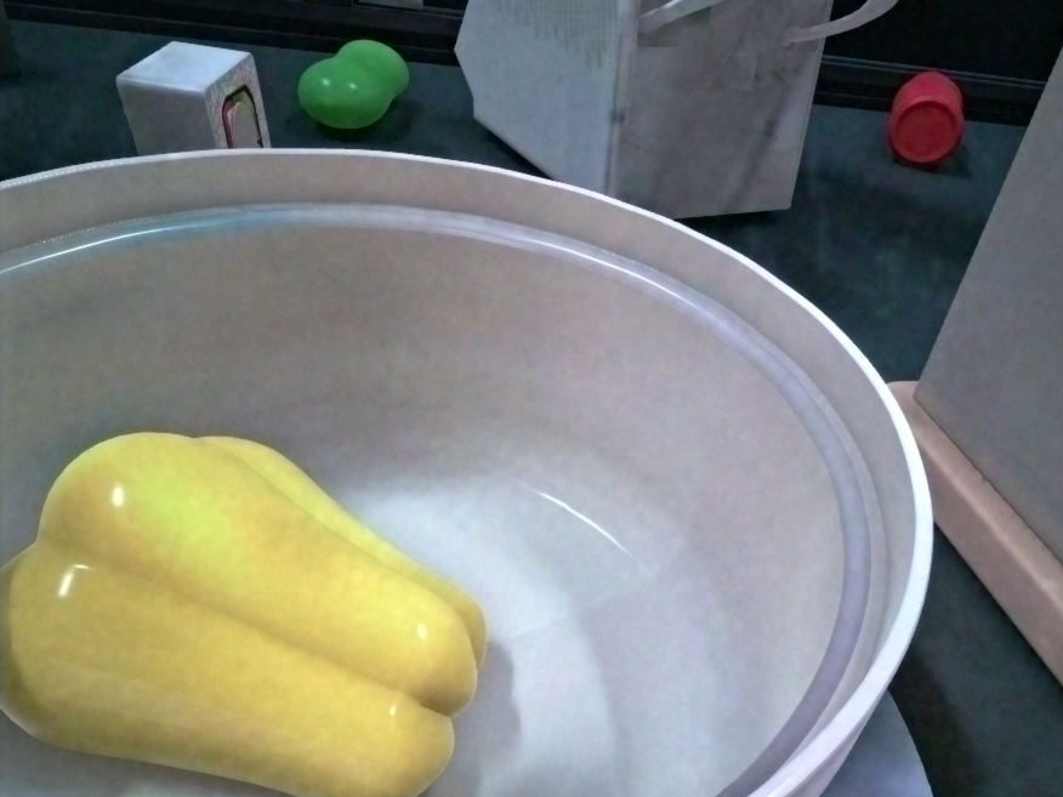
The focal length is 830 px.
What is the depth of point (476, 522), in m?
0.146
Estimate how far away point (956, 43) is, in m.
0.435
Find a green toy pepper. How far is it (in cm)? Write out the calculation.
Position in the image: (356, 97)
Opposite edges: (335, 55), (376, 119)
Span in pixels = √((376 - 335)² + (119 - 55)²) = 76 px
True span ≈ 2.5 cm
Depth = focal length · true span / span in pixels = 830 · 2.5 / 76 = 27.3 cm
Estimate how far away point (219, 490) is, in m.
0.103
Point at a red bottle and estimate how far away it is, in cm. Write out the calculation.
Position in the image: (937, 125)
Opposite edges: (889, 118), (963, 118)
Span in pixels = 963 - 889 = 74 px
True span ≈ 2.9 cm
Depth = focal length · true span / span in pixels = 830 · 2.9 / 74 = 32.5 cm
